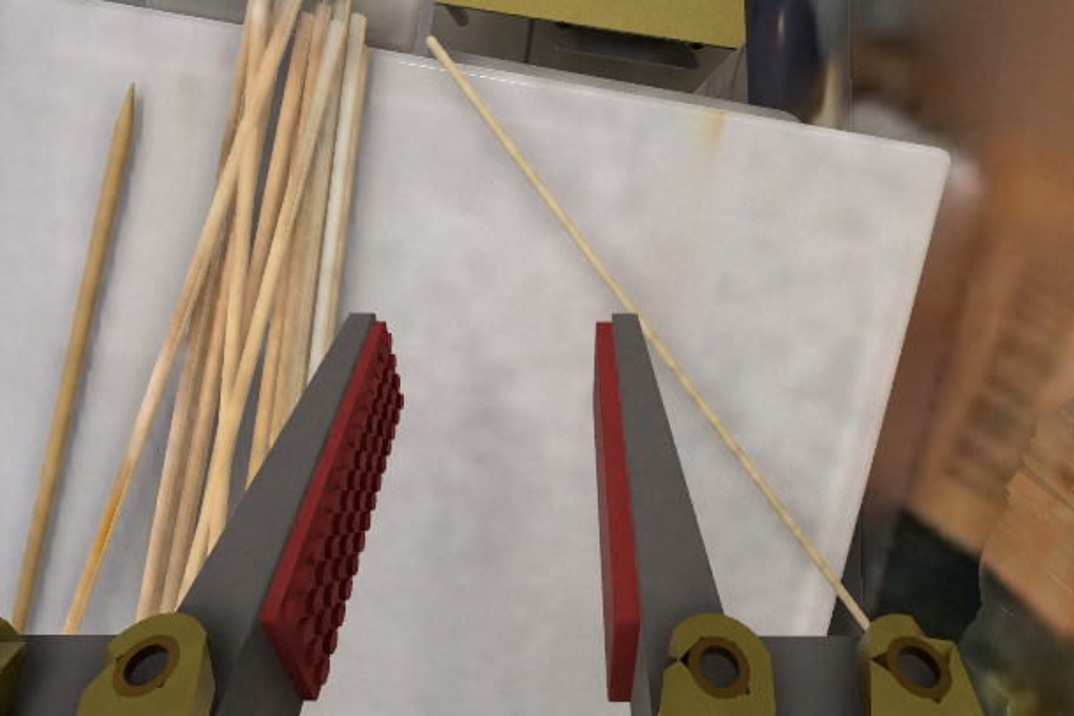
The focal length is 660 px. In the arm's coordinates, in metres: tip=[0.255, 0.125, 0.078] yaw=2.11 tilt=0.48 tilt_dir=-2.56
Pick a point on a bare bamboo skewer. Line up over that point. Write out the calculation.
Bare bamboo skewer: at (59, 443)
Where the gripper would land: (525, 313)
Gap right in the picture ≈ -0.138 m
Gap up in the picture ≈ -0.038 m
Picture right, in the arm's axes = (cos(yaw), sin(yaw)) = (cos(2.11), sin(2.11)) = (-0.513, 0.858)
Picture up, in the arm's axes = (-sin(yaw), cos(yaw)) = (-0.858, -0.513)
Move = gap right × picture right + gap up × picture up = -0.138 × (-0.513, 0.858) + (-0.038) × (-0.858, -0.513) = (0.103, -0.099) m
New position = tip + move = (0.255, 0.125) + (0.103, -0.099) = (0.358, 0.026) m
Length of the move = √(0.103² + (-0.099)²) = 0.143 m
Lined up already (within 0.02 m)? 0.143 ≥ 0.02, so no
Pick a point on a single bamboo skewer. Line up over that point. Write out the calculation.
Single bamboo skewer: at (431, 44)
Where the gripper would land: (525, 313)
Gap right in the picture ≈ -0.024 m
Gap up in the picture ≈ 0.074 m
Picture right, in the arm's axes = (cos(yaw), sin(yaw)) = (cos(2.11), sin(2.11)) = (-0.513, 0.858)
Picture up, in the arm's axes = (-sin(yaw), cos(yaw)) = (-0.858, -0.513)
Move = gap right × picture right + gap up × picture up = -0.024 × (-0.513, 0.858) + 0.074 × (-0.858, -0.513) = (-0.051, -0.059) m
New position = tip + move = (0.255, 0.125) + (-0.051, -0.059) = (0.204, 0.066) m
Length of the move = √((-0.051)² + (-0.059)²) = 0.078 m
Lined up already (within 0.02 m)? 0.078 ≥ 0.02, so no
